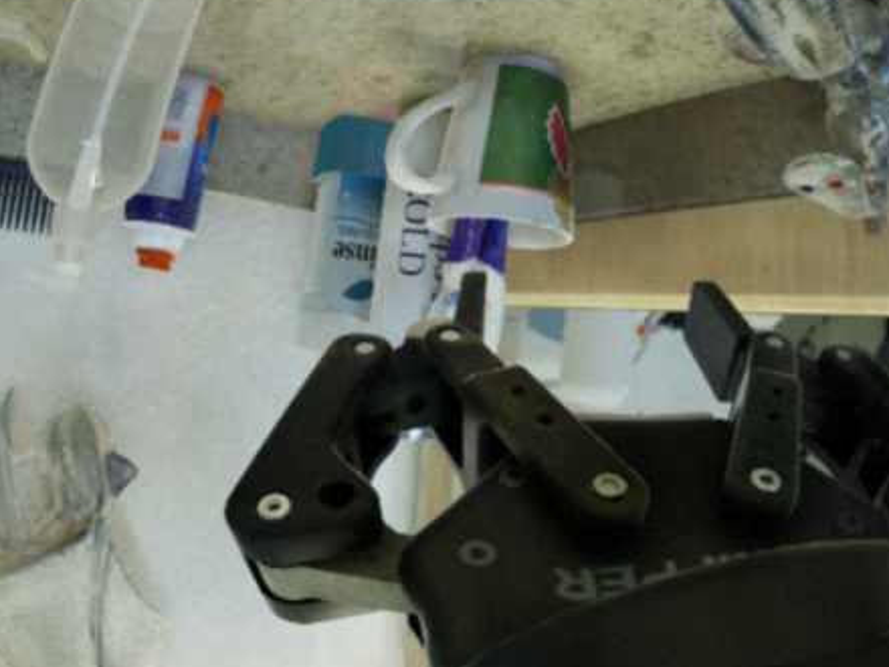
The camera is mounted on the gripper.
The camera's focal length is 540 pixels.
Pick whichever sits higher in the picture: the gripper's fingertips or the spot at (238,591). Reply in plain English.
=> The gripper's fingertips are higher in the picture.
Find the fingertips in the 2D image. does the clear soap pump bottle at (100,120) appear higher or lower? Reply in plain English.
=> The clear soap pump bottle at (100,120) is higher in the 2D image.
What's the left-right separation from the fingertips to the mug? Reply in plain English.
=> 3.2cm left, more or less.
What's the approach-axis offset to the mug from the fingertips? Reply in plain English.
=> Roughly 15.6cm ahead of the tips.
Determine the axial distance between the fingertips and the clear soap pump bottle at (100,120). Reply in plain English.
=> 5.1cm from the fingertips.
